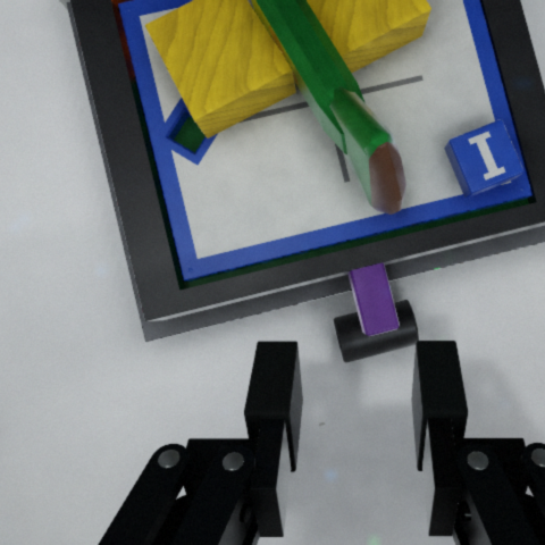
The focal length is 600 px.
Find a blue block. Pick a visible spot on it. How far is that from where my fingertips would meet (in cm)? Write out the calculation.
Where the fingertips would meet: at (356, 370), depth ≈ 12.5 cm
Blue block: at (492, 162), depth ≈ 16.2 cm
Ahead = object depth − fingertip depth = 16.2 − 12.5 = 3.7 cm
Right of the fingertips ≈ 3.6 cm
Down from the fingertips ≈ -5.0 cm
Total distance = √(ahead² + right² + down²) = √(3.7² + 3.6² + (-5.0)²) = 7.2 cm
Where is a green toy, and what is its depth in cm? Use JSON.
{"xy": [299, 42], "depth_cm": 14.5}
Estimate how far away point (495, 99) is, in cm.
17.1
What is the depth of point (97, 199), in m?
0.21
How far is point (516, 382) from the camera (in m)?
0.21
